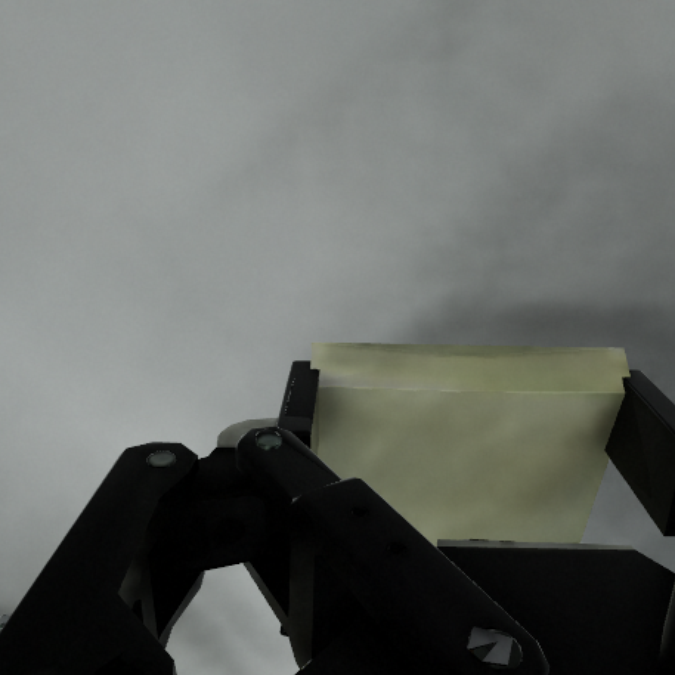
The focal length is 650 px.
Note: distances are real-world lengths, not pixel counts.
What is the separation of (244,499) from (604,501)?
0.663ft

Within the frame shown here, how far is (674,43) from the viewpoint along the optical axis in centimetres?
17.6

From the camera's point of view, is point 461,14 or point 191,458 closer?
point 191,458

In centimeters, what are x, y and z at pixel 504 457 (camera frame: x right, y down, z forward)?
(4.2, 3.0, 16.3)

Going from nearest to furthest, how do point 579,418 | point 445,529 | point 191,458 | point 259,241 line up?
point 191,458, point 579,418, point 445,529, point 259,241

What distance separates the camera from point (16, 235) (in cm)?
21.7

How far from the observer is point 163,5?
17.8 centimetres

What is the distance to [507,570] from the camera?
0.092 meters

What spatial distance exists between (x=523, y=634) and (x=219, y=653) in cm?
30.2

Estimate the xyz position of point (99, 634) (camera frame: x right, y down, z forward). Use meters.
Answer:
(-0.028, 0.035, 0.077)

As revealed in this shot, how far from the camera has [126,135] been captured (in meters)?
0.197

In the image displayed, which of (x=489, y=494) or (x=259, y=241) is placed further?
(x=259, y=241)

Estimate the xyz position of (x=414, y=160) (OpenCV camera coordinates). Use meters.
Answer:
(0.024, -0.054, 0.197)

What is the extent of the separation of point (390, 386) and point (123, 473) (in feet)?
0.217

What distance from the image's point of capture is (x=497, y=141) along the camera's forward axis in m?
0.193

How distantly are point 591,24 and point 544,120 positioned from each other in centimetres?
2.7

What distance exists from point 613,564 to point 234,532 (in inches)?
2.46

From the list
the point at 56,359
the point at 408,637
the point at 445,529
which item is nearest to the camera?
the point at 408,637

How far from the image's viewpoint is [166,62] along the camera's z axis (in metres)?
0.186

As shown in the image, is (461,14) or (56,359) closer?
(461,14)

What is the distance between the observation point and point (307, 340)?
233 mm

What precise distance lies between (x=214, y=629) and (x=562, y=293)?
9.30 inches

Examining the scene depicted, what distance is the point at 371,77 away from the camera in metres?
0.185
